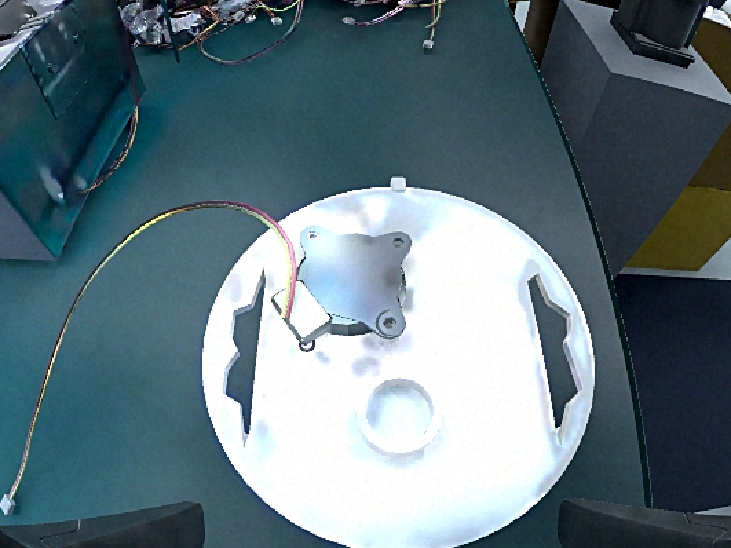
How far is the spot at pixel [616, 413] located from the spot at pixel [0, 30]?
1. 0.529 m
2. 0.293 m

2. 0.293 m

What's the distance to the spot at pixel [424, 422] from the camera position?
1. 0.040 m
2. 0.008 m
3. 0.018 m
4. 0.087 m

4. 0.087 m

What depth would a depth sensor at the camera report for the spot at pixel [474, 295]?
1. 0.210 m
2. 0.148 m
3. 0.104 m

3. 0.104 m

